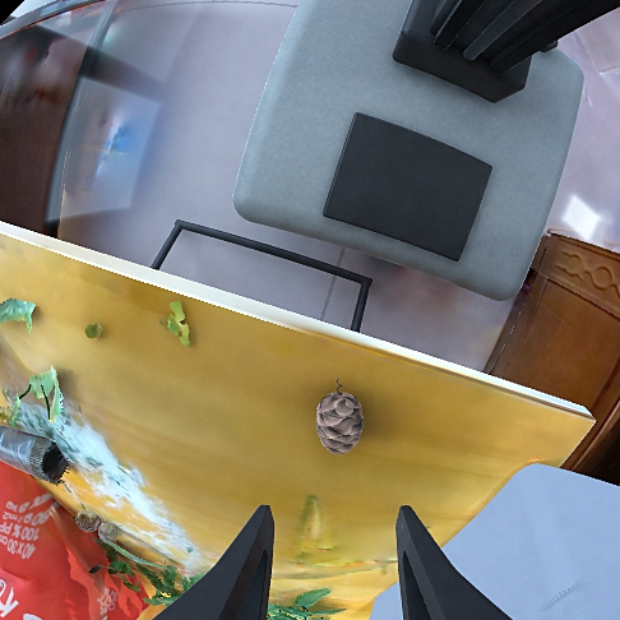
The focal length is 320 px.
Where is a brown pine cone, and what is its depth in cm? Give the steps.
Position in the image: (341, 424)
Edge pixels: (320, 438), (357, 400)
Apparent size = √((357 - 320)² + (438 - 400)²) = 53 px
Real size ≈ 2.3 cm
Depth = focal length × real size / apparent size = 320 × 2.3 / 53 = 13.9 cm
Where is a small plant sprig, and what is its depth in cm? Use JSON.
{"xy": [50, 380], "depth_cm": 13.7}
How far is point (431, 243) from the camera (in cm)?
40.2
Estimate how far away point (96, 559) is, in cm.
22.3
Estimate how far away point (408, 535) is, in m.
0.077
